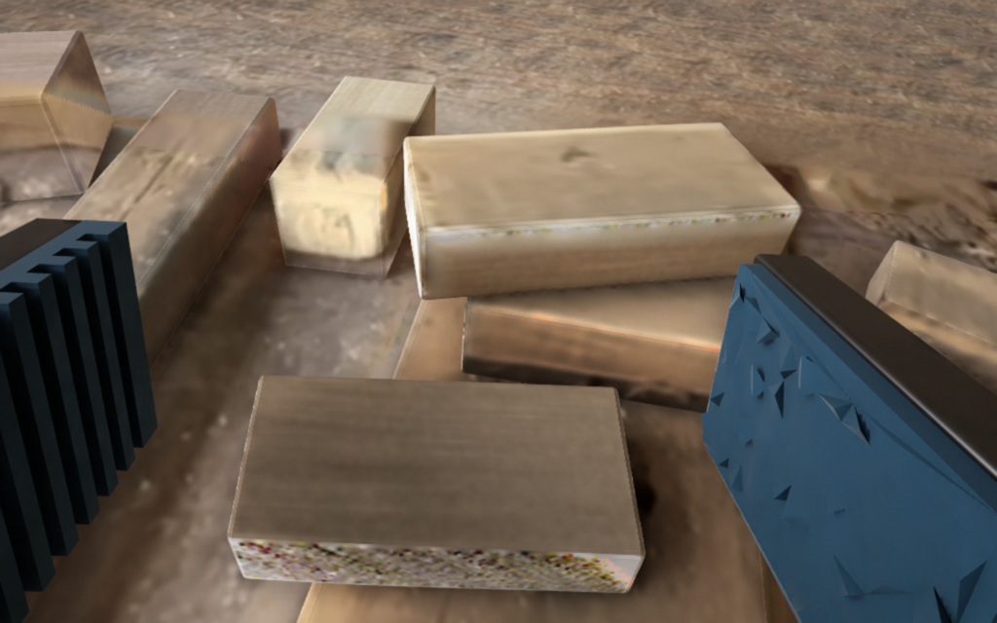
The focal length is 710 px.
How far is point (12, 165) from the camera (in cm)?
14.8
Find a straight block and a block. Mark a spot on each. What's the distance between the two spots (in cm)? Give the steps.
Straight block: at (576, 238), depth ~ 9.4 cm
Block: at (507, 498), depth ~ 8.2 cm
Difference across the image ~ 3.3 cm
Depth difference = 9.4 - 8.2 = 1.2 cm
Distance = sqrt(difference across the image**2 + depth difference**2) = sqrt(3.3**2 + 1.2**2) = 3.5 cm
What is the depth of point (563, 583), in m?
0.084
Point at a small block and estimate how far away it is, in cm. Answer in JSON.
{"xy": [318, 185], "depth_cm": 13.1}
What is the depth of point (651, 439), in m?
0.103
